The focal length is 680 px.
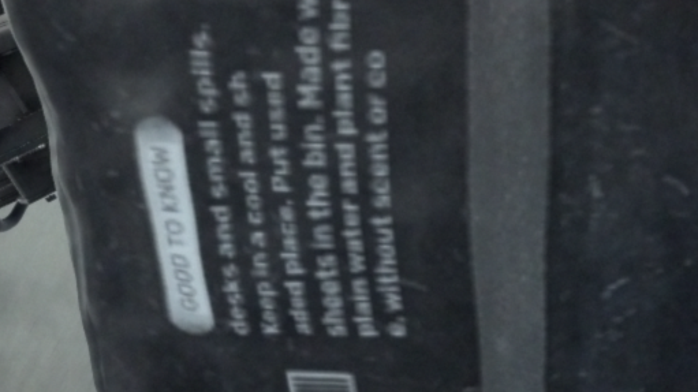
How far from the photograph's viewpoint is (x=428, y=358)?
67 mm

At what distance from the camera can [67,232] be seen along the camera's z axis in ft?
0.240

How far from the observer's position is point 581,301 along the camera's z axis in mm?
65

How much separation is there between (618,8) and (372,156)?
2.5cm

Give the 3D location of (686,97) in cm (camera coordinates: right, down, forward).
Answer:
(3.1, -0.9, 6.0)

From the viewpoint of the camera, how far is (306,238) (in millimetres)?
64

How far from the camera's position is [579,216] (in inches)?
2.46

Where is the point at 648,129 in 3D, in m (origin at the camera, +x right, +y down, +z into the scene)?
(0.027, -0.006, 0.060)

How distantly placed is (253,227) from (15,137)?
10.28 inches

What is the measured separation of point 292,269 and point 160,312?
0.047 feet

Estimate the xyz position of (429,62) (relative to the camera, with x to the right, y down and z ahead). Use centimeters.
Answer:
(0.7, -1.2, 5.9)

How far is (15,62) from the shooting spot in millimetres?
298

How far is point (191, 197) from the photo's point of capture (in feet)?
0.209

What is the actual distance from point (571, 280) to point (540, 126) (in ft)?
0.052

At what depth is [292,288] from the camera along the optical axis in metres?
0.066

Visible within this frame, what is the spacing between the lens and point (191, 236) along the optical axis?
6.5 cm

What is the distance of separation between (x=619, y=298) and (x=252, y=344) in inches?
1.47
